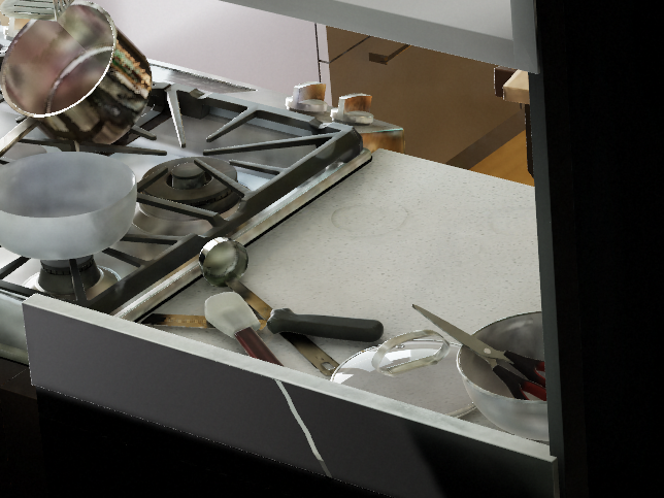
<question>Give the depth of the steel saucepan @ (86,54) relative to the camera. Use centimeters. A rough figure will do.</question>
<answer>Depth: 484 cm.</answer>
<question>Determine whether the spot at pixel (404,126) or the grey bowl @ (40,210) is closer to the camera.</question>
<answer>Looks like the grey bowl @ (40,210).</answer>
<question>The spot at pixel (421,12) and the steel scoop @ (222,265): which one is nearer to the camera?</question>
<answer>the spot at pixel (421,12)</answer>
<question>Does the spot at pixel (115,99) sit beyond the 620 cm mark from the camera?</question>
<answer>no</answer>
